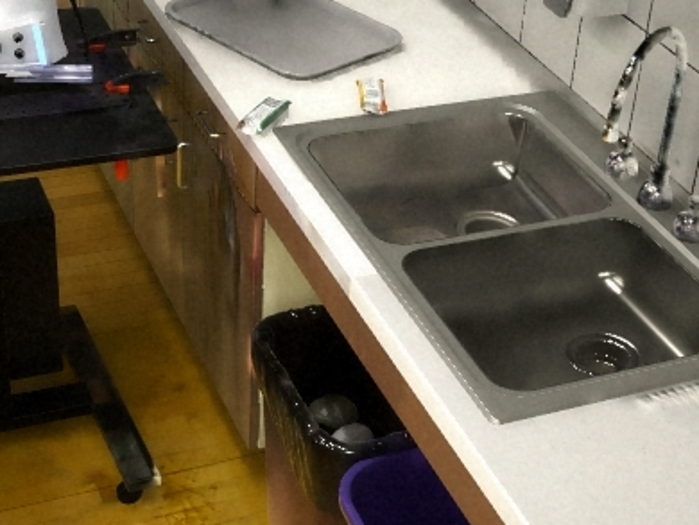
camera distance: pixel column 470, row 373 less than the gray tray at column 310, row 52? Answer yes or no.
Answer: Yes
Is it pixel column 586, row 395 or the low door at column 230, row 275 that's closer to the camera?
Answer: Weighing pixel column 586, row 395 against the low door at column 230, row 275 for camera distance, the nearer is pixel column 586, row 395.
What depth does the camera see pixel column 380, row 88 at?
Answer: From the viewpoint of this photo, pixel column 380, row 88 is 256 cm away.
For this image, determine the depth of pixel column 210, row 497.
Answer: The picture puts pixel column 210, row 497 at a depth of 293 cm.
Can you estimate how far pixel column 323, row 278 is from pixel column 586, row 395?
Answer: Measured in 3D, the distance from pixel column 586, row 395 to pixel column 323, row 278 is 58 cm.
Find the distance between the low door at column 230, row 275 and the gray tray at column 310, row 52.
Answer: distance from the low door at column 230, row 275 to the gray tray at column 310, row 52 is roughly 46 cm
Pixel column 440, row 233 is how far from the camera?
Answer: Pixel column 440, row 233 has a depth from the camera of 245 cm.
